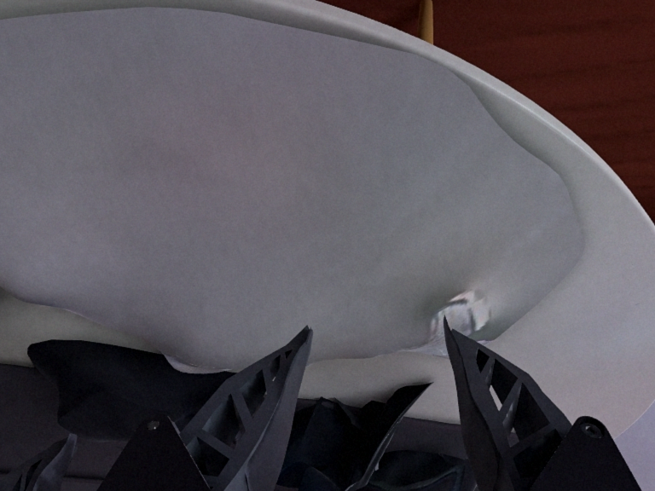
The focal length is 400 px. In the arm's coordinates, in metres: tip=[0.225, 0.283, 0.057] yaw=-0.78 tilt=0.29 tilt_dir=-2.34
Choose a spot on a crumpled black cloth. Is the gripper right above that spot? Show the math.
Crumpled black cloth: pixel (344, 458)
Spot straight below the gripper: (379, 211)
Gap right in the image ≈ -0.038 m
Gap up in the image ≈ -0.289 m
Image right, in the arm's axes = (cos(yaw), sin(yaw)) = (cos(-0.78), sin(-0.78)) = (0.711, -0.703)
Image up, in the arm's axes = (-sin(yaw), cos(yaw)) = (0.703, 0.711)
Move = gap right * image right + gap up * image up = -0.038 * (0.711, -0.703) + (-0.289) * (0.703, 0.711) = (-0.230, -0.179) m
Goal = tip + move = (0.225, 0.283) + (-0.230, -0.179) = (-0.005, 0.104) m
Length of the move = sqrt((-0.230)^2 + (-0.179)^2) = 0.291 m
Lined up (within 0.02 m)? 0.291 >= 0.02, so no
